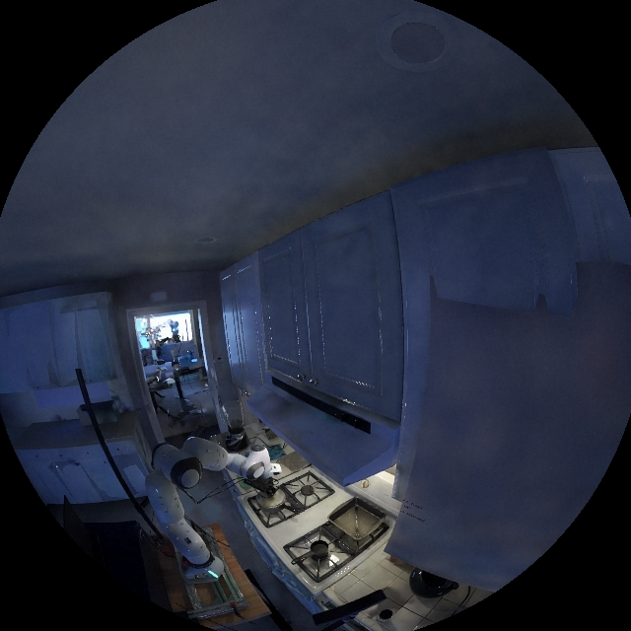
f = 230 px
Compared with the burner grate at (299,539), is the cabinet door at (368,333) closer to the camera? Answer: yes
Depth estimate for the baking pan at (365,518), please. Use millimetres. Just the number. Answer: 798
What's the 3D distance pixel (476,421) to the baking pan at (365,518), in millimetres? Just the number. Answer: 925
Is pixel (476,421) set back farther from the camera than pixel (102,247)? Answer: no
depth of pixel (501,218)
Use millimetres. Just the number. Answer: 285
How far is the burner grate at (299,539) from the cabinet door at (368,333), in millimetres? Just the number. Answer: 1042
